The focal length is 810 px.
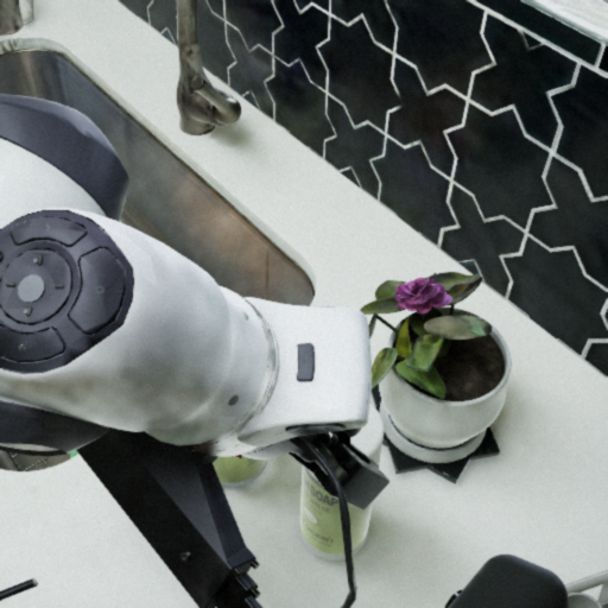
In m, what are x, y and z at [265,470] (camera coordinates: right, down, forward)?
(-0.037, 0.160, 0.774)

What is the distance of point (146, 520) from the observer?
1.541 feet

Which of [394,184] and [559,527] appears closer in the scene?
[559,527]

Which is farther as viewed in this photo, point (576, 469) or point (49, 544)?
point (576, 469)

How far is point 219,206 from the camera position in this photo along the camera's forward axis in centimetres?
107.5

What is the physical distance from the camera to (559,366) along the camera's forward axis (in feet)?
2.827

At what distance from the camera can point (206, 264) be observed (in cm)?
119.0

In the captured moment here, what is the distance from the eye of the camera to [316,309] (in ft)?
1.436

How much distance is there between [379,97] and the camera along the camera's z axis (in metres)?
0.924

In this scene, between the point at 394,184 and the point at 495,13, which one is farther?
the point at 394,184

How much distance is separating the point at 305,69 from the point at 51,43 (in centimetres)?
48.9

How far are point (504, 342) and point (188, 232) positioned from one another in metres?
0.593

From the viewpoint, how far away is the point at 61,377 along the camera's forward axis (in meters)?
0.313

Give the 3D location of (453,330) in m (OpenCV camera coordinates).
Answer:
(0.124, 0.022, 0.673)

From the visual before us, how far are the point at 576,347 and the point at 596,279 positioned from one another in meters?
0.100

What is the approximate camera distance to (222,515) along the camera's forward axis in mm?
455

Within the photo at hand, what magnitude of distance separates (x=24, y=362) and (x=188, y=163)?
0.816m

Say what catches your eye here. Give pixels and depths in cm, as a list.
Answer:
- black jagged slab (399,457): 77.6 cm
- potted plant (436,381): 68.2 cm
